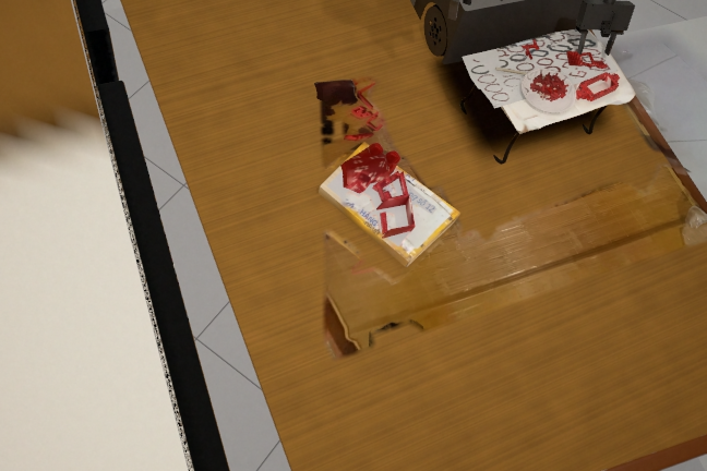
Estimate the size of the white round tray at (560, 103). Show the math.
Physical span ≈ 17.6 cm
Opposite edges: (521, 90), (574, 90)
Apparent span = 574 − 521 = 53 px
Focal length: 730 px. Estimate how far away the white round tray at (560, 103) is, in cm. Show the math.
Distance = focal length × physical span ÷ apparent span = 730 × 17.6 ÷ 53 = 242.4 cm
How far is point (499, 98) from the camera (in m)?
2.352
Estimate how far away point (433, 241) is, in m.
2.365
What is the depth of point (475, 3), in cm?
243.4
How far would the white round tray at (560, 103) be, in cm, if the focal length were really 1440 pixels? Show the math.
Distance = focal length × physical span ÷ apparent span = 1440 × 17.6 ÷ 53 = 478.2 cm
